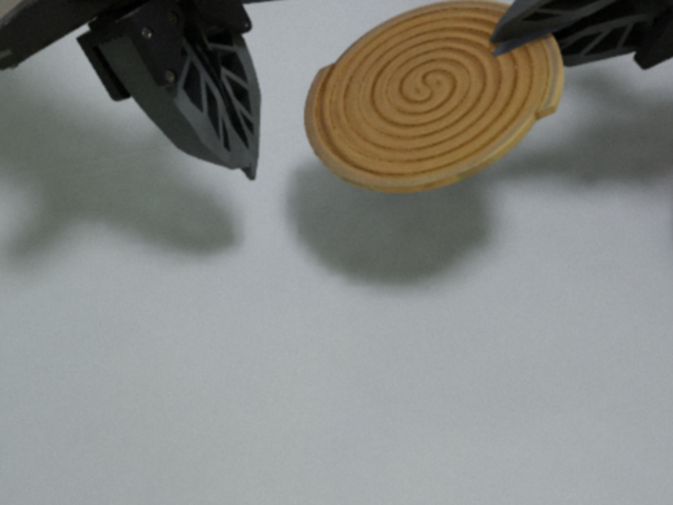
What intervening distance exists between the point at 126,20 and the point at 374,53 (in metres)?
0.135

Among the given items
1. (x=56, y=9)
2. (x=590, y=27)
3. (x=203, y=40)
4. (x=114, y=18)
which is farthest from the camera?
(x=590, y=27)

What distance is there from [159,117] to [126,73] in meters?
0.023

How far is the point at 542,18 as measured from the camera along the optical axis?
1.405ft

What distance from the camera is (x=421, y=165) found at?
41.0 centimetres

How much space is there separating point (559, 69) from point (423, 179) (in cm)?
7.9

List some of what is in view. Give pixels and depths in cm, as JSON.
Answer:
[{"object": "brown mosquito coil", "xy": [436, 139], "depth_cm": 41.6}]

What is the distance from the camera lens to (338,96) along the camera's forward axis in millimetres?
455

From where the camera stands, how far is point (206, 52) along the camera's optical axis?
1.343 feet

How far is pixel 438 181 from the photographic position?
403 mm

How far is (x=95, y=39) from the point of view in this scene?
1.292ft

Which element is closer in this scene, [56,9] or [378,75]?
[56,9]

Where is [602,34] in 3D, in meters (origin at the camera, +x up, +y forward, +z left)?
(0.101, 0.441, -0.124)

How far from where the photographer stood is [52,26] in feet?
1.171

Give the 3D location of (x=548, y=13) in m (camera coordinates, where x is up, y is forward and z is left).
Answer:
(0.108, 0.429, -0.096)

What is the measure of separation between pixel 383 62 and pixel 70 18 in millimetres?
157

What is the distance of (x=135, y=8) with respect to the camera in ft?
1.274

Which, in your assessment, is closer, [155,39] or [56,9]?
[56,9]
